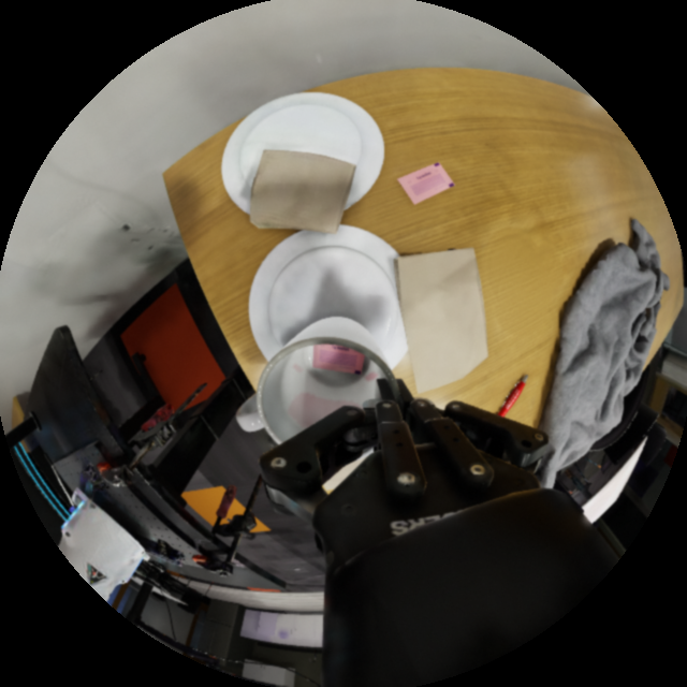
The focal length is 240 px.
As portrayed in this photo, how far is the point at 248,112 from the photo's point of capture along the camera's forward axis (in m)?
0.301

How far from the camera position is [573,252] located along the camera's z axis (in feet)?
0.760

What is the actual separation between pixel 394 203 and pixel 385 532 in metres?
0.272

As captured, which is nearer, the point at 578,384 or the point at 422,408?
the point at 422,408

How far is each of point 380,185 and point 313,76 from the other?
1.183 ft

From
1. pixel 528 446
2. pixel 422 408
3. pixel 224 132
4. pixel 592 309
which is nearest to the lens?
pixel 528 446

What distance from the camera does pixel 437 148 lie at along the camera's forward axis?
0.205m

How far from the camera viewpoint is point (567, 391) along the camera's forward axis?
0.824 feet

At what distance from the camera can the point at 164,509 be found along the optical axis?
216 millimetres

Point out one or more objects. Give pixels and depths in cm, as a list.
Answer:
- white plate (355, 136): 19.4 cm
- gray cloth (597, 363): 22.9 cm
- pink packet (420, 186): 21.8 cm
- brown napkin (451, 353): 27.2 cm

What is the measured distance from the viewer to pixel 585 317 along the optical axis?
0.771 feet

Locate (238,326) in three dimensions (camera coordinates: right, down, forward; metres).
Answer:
(-0.122, -0.019, 0.263)

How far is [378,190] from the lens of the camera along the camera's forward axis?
0.223 meters

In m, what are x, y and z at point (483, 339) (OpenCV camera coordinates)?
(0.174, -0.005, 0.266)

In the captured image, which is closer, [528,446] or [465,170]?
[528,446]

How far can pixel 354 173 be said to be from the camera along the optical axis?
213 millimetres

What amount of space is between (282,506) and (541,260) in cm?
37.9

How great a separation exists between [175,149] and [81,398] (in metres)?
0.485
